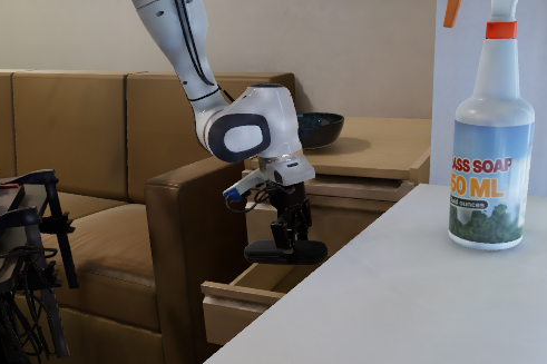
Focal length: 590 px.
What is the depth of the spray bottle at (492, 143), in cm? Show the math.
True span ≈ 22.9 cm
Endpoints: (484, 249), (501, 39)
Span in the image = √((501 - 484)² + (249 - 39)²) = 211 px
Distance from the camera = focal length · true span / span in the image = 590 · 22.9 / 211 = 64.0 cm
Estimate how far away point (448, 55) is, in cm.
85.9
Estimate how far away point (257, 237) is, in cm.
136.8
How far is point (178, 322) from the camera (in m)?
1.41
